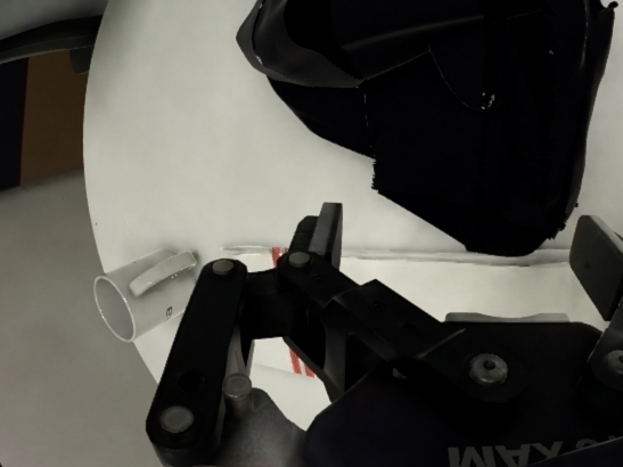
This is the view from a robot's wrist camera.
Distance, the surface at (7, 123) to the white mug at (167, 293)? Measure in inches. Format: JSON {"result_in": 38.6}
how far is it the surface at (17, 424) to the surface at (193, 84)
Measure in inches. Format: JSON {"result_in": 31.8}
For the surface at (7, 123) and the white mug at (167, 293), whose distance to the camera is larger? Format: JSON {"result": "surface at (7, 123)"}
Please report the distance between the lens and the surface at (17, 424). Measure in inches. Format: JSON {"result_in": 29.4}
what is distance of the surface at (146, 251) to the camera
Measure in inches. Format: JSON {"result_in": 22.2}
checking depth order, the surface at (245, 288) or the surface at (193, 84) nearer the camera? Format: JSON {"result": "surface at (245, 288)"}
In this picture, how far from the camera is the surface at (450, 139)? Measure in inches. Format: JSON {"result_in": 9.4}
